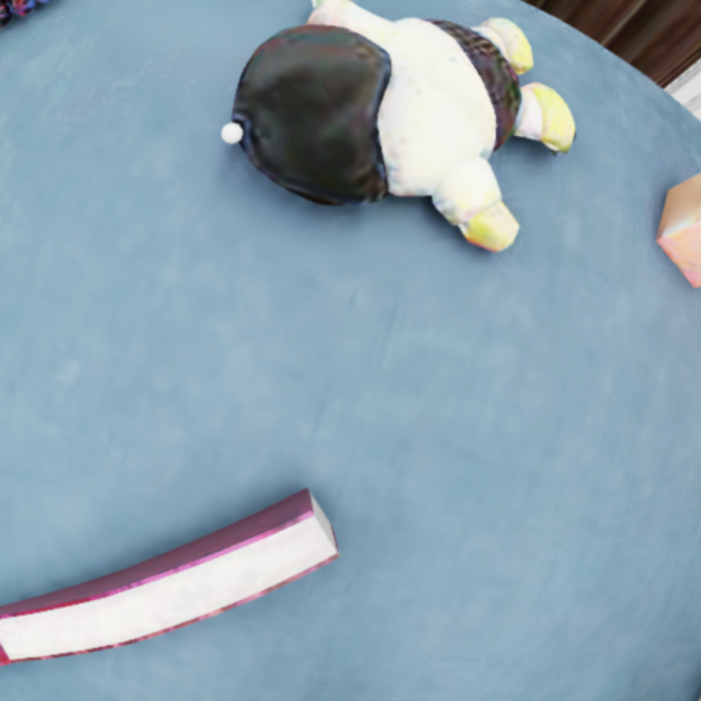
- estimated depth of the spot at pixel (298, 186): 0.161 m.
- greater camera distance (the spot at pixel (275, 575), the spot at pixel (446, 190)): The spot at pixel (446, 190).
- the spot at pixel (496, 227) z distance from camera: 0.184 m.
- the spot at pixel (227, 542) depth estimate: 0.150 m.
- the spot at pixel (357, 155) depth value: 0.149 m.
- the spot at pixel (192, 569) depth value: 0.141 m.
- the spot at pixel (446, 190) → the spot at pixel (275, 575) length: 0.173 m.
